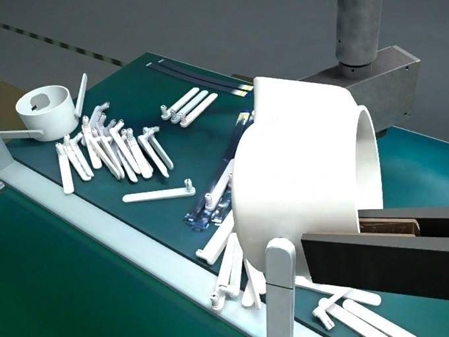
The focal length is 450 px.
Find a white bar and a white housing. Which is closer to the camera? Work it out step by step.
White bar: at (283, 279), depth ~ 20.6 cm
White housing: at (49, 103), depth ~ 81.8 cm
Compare the depths: 20.6 < 81.8
Answer: white bar
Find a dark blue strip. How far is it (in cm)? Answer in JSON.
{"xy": [212, 183], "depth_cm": 65.8}
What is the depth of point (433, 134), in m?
1.784
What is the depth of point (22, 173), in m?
0.720
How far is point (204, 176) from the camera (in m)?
0.678
